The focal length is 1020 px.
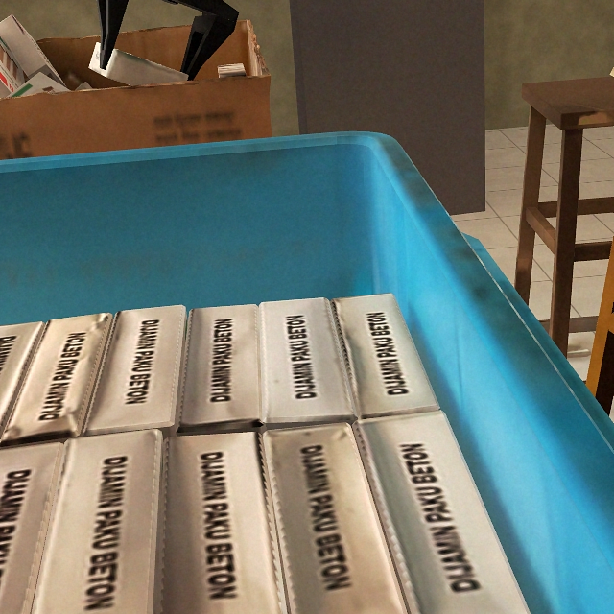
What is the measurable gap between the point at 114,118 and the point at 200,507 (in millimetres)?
631

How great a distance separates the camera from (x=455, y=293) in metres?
0.296

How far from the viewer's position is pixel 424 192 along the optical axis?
0.381 metres

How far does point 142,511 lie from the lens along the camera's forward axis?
0.253 metres

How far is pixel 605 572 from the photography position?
178mm

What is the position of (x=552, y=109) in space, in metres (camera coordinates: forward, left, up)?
(1.861, -0.445, 0.358)

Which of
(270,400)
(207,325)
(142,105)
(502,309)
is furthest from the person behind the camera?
(142,105)

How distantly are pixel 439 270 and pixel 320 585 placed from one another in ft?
0.404

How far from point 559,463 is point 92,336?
199mm

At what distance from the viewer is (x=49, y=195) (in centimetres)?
47.2

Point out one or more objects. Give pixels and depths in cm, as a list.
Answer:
- wooden stool [557,97]: 192.7 cm

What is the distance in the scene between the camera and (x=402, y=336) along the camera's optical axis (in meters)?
0.344

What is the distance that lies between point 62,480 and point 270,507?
57mm

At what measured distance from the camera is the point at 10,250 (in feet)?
1.575

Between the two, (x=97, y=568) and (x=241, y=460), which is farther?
(x=241, y=460)

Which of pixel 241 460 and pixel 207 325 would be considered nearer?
pixel 241 460

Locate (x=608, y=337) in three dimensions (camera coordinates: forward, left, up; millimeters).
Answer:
(1613, -475, -48)

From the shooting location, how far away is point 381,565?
0.229m
